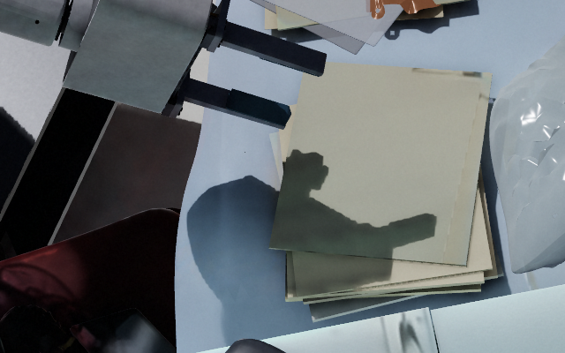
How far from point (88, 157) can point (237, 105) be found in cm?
79.4

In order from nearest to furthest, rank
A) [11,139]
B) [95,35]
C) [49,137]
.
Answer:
[95,35] < [11,139] < [49,137]

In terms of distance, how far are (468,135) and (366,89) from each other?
10.3cm

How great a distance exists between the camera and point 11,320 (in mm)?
1861

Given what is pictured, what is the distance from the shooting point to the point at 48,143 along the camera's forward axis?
2.384 meters

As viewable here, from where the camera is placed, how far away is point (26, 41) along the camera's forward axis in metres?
2.278

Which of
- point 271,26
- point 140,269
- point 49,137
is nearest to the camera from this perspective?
point 271,26

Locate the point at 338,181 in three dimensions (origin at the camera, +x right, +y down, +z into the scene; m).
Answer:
(0.048, 0.004, 1.619)

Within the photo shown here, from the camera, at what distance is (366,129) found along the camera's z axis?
1.641 metres

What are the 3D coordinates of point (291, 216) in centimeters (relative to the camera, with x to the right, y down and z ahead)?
(0.8, 3.4, 160.7)

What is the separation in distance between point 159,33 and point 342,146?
0.233 metres

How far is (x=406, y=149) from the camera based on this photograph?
5.332 feet

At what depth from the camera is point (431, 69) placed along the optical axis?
1.663m

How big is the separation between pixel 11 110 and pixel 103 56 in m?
0.729

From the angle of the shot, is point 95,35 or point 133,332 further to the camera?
point 133,332

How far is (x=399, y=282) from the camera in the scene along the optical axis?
156.5 centimetres

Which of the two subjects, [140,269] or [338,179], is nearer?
[338,179]

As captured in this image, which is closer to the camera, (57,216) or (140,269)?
(140,269)

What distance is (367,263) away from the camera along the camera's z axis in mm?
1577

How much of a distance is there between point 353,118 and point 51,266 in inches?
17.10

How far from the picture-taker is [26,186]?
7.729 feet

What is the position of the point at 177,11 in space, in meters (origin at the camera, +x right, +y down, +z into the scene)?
(-0.082, -0.130, 1.471)

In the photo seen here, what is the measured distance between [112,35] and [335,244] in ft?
0.870
